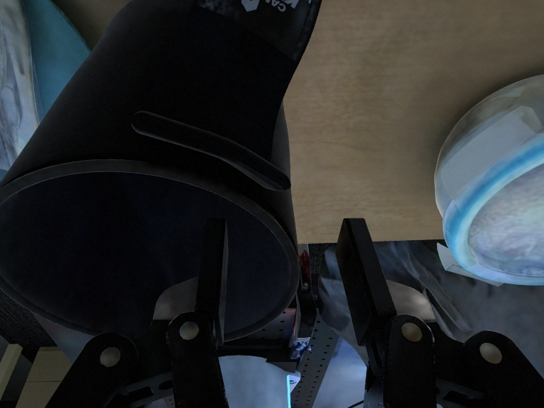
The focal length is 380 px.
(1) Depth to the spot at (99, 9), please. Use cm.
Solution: 23.0
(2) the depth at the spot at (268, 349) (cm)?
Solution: 55.8
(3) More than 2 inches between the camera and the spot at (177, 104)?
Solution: yes
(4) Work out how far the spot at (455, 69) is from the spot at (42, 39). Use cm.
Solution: 27.1
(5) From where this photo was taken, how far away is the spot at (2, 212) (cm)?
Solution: 11.8
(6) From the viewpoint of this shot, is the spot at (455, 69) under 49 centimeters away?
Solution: yes
